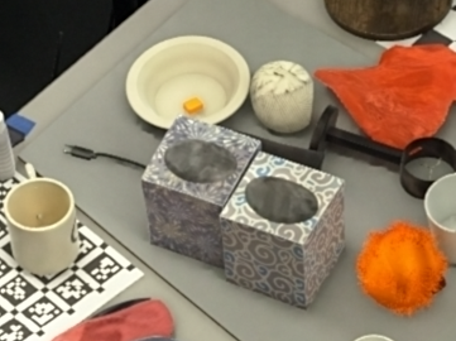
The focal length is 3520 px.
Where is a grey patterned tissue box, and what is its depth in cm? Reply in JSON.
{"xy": [293, 257], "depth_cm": 419.4}
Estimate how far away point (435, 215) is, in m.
4.296
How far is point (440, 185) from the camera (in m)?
4.276
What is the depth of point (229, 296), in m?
4.295
